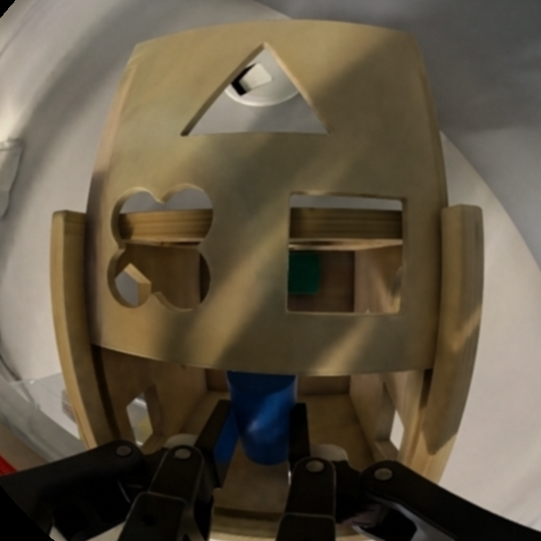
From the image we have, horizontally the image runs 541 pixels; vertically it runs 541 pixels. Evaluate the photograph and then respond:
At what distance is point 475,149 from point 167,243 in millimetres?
252

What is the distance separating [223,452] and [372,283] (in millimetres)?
116

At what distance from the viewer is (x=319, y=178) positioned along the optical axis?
0.070m

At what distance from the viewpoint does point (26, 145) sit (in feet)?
0.763

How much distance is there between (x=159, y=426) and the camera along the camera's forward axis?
12.7 centimetres

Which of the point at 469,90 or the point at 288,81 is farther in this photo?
the point at 288,81

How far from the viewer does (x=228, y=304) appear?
0.242 feet

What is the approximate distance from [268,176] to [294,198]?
0.430 feet

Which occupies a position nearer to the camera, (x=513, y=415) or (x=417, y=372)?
(x=417, y=372)

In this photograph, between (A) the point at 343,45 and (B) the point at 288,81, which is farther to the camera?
(B) the point at 288,81

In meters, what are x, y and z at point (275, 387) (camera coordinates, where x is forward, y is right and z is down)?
(0.089, 0.001, 0.043)

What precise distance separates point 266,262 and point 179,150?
0.046 m

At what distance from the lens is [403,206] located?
0.070m

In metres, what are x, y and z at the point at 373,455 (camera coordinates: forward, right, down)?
(0.115, 0.056, 0.109)

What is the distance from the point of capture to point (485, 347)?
0.609 feet

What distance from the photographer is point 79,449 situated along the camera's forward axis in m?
0.101

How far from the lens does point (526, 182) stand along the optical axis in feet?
0.424
